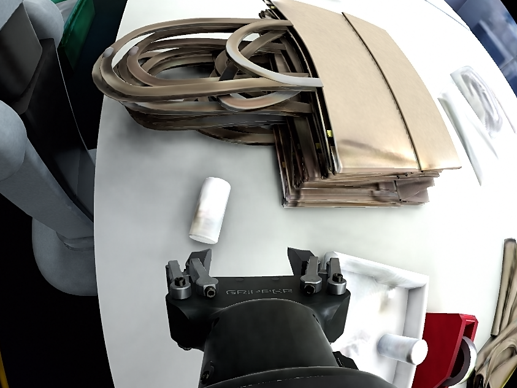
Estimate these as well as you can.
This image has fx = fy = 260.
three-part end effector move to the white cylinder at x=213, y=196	2 inches left / 2 inches up / 3 inches forward
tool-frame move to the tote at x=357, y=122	5 inches right / 5 inches up / 3 inches forward
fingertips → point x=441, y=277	16 inches
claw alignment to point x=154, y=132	5 inches left / 5 inches up
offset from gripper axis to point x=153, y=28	5 inches left / 11 inches up
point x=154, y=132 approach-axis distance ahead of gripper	6 inches
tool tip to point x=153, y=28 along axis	4 inches
